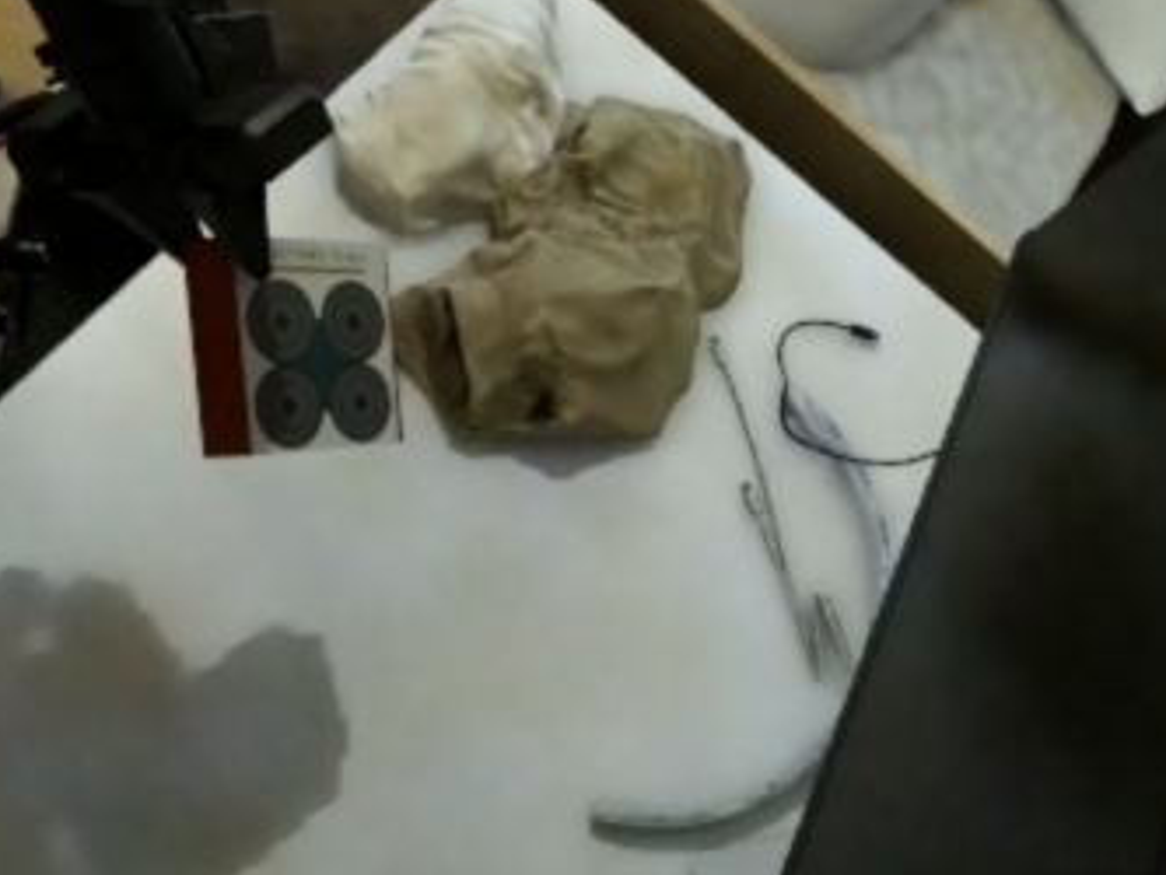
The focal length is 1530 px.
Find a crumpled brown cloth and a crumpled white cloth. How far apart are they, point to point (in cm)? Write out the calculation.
Crumpled brown cloth: pixel (660, 197), depth ≈ 128.3 cm
Crumpled white cloth: pixel (502, 43), depth ≈ 119.9 cm
Gap in the image plane ≈ 15.7 cm
Depth gap = 128.3 − 119.9 = 8.4 cm
Total distance = √(gap in the image plane² + depth gap²) = √(15.7² + 8.4²) = 17.8 cm
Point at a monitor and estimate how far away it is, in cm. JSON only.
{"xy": [1132, 369], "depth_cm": 89.4}
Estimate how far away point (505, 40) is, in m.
1.201
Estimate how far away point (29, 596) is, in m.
1.001
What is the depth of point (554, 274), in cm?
114.5
